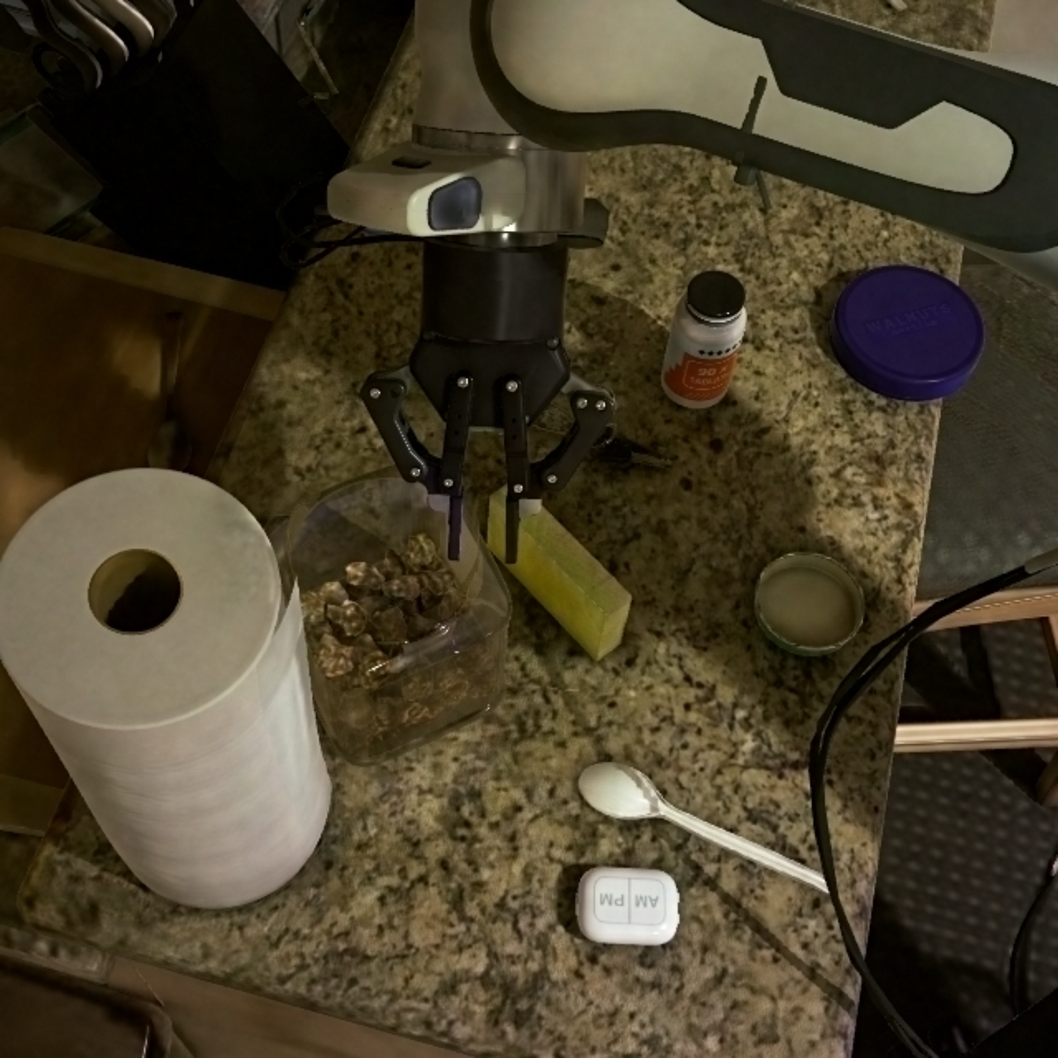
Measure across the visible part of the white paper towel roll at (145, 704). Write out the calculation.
Actual size: about 13.1 cm
Edges: (59, 756), (302, 611)
Size in the image = sqrt((302 - 59)^2 + (756 - 611)^2) = 283 px
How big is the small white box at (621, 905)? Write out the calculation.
Actual size: about 6.1 cm
Edges: (575, 903), (677, 908)
Size in the image = sqrt((677 - 575)^2 + (908 - 903)^2) = 102 px
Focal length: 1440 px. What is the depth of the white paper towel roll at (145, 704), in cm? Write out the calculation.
Depth = focal length * actual size / size in the image = 1440 * 13.1 / 283 = 66.7 cm
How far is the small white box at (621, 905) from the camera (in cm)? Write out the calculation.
Depth = focal length * actual size / size in the image = 1440 * 6.1 / 102 = 86.1 cm
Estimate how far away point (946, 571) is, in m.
1.408
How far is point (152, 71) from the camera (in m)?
1.068
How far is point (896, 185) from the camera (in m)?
0.542
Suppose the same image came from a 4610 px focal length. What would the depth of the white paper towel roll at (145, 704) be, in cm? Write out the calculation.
Depth = focal length * actual size / size in the image = 4610 * 13.1 / 283 = 213.4 cm
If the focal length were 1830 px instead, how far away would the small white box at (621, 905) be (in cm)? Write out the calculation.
Depth = focal length * actual size / size in the image = 1830 * 6.1 / 102 = 109.4 cm
